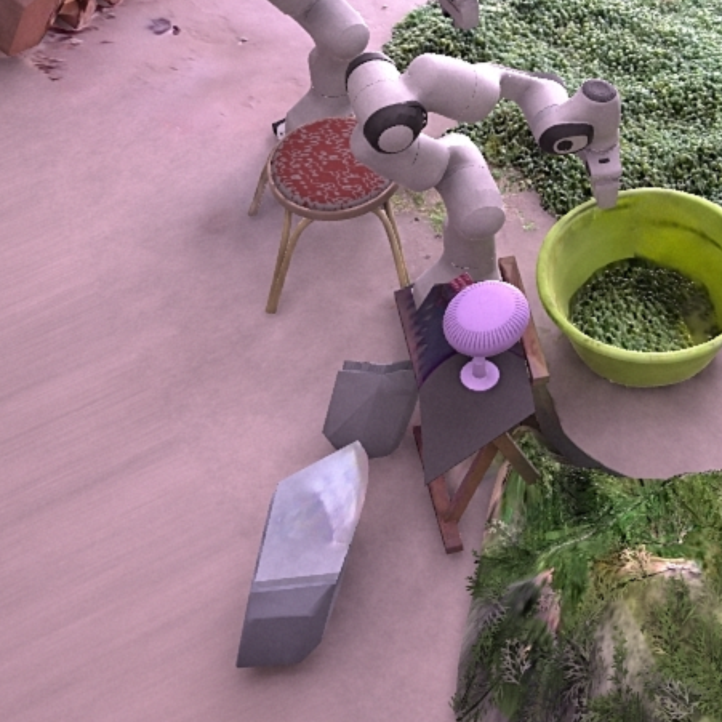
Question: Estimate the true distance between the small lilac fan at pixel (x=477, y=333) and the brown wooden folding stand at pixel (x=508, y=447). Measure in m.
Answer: approximately 0.24 metres

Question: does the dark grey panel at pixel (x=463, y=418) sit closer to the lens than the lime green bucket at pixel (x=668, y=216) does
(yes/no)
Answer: yes

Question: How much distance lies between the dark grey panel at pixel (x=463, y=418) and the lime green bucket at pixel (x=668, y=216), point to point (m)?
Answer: approximately 0.81 metres

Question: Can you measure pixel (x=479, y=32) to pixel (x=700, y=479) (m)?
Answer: approximately 1.49 metres

